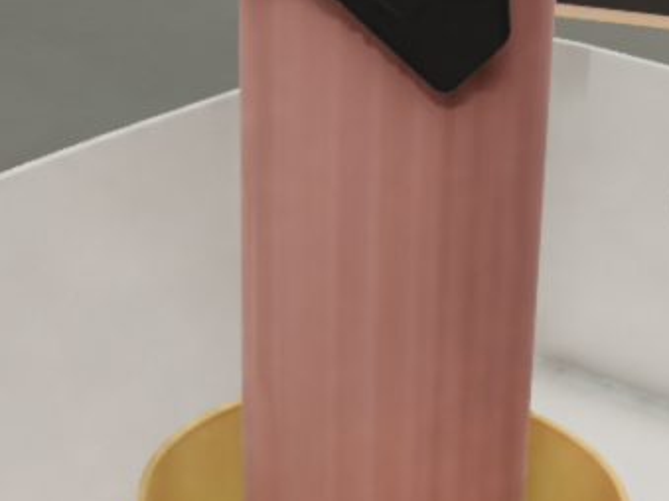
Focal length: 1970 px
measured distance the spot at <6, 241> to the spot at <196, 105> (centimeters) ... 6.0
the spot at <196, 105> z-depth (centimeters) ... 43.6
the spot at <336, 2> observed depth (centimeters) ... 25.5
nearer item, the spot at <596, 492> vs the spot at <70, 50> ... spot at <596, 492>
